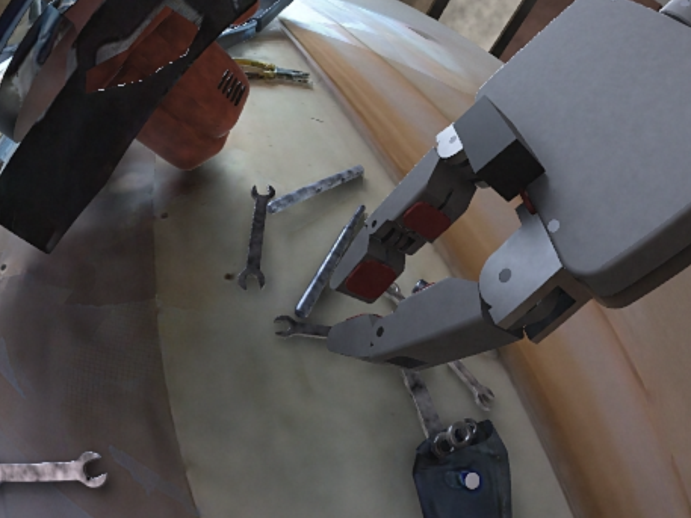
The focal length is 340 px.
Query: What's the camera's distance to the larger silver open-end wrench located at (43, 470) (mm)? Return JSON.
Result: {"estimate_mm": 132}
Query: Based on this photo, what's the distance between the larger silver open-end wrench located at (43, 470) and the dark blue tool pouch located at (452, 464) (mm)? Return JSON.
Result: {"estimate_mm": 282}
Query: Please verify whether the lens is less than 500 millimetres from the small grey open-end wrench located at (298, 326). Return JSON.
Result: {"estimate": true}
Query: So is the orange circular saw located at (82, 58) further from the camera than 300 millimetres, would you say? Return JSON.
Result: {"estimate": false}
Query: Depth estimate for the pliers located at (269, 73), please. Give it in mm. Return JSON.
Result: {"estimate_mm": 512}
